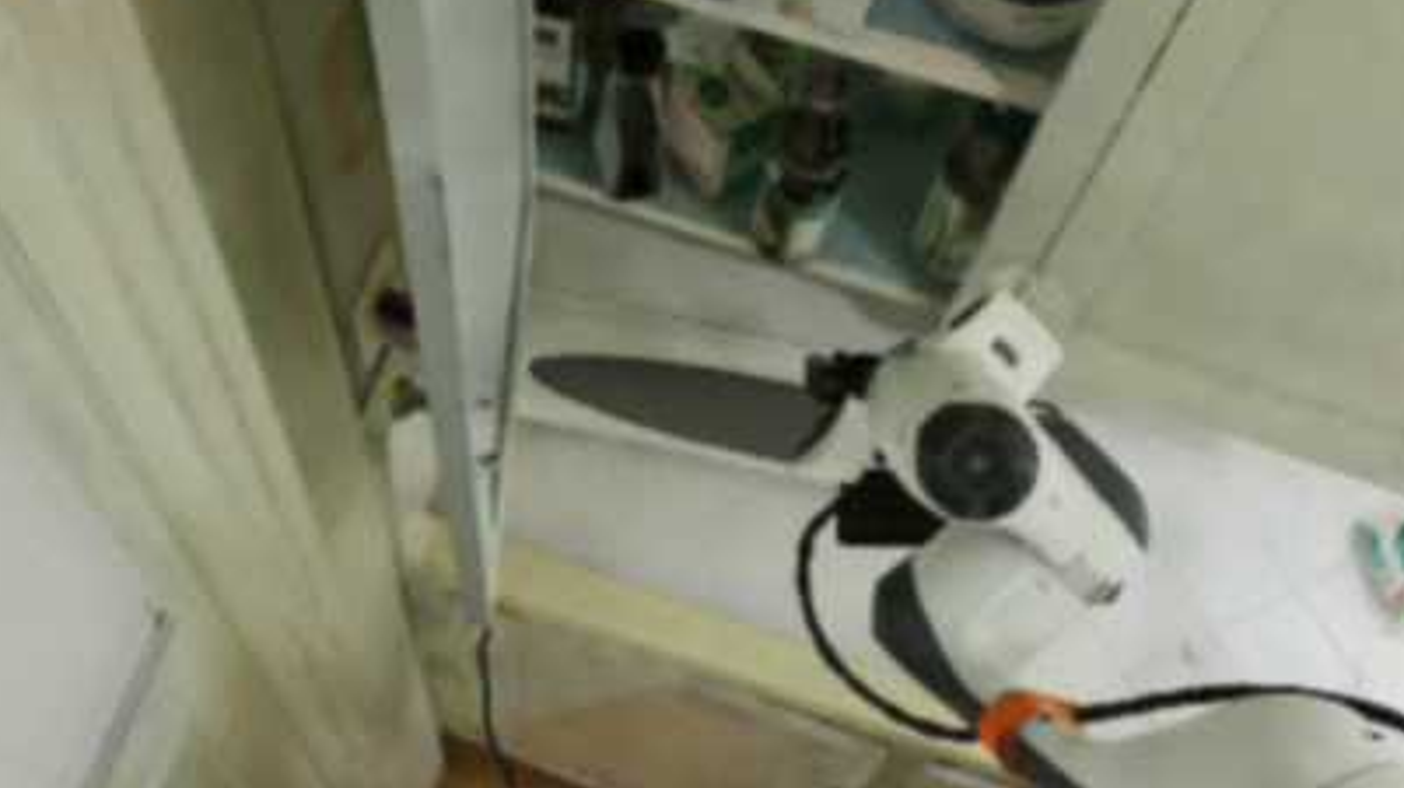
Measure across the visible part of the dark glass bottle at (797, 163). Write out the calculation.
Real size ≈ 6.5 cm
Edges: (767, 156), (846, 175)
Size in the image = sqrt((846 - 767)^2 + (175 - 156)^2) = 81 px
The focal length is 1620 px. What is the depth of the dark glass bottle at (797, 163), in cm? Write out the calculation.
Distance from the camera = focal length * real size / size in the image = 1620 * 6.5 / 81 = 130.0 cm
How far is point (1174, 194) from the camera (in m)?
1.14
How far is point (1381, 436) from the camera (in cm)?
130.2
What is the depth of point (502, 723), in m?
2.23
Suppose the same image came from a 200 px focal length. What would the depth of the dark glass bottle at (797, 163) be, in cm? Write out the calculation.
Distance from the camera = focal length * real size / size in the image = 200 * 6.5 / 81 = 16.0 cm
